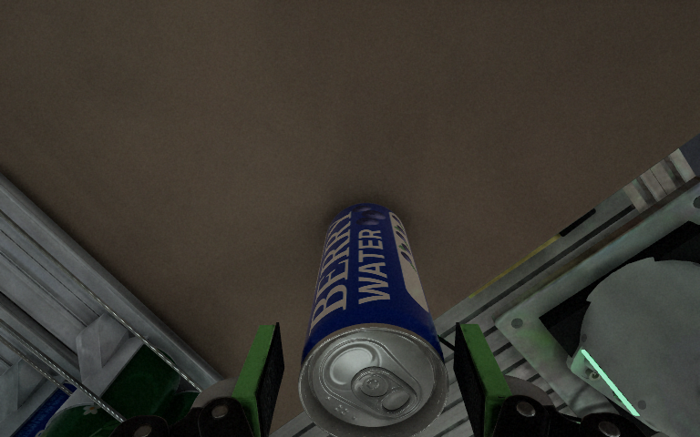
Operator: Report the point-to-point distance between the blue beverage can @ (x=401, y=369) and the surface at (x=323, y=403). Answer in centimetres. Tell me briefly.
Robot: 3.2 centimetres
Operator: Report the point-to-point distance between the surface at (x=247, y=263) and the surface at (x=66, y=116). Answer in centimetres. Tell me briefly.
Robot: 14.1 centimetres
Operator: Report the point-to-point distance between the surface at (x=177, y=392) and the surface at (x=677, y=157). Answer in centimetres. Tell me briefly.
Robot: 49.0 centimetres
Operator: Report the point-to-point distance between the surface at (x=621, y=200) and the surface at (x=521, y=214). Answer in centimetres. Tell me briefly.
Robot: 21.0 centimetres
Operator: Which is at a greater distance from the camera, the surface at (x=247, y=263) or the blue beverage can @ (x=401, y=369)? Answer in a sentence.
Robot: I'd go with the surface at (x=247, y=263).
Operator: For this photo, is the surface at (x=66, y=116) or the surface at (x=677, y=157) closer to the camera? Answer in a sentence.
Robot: The surface at (x=66, y=116) is nearer.
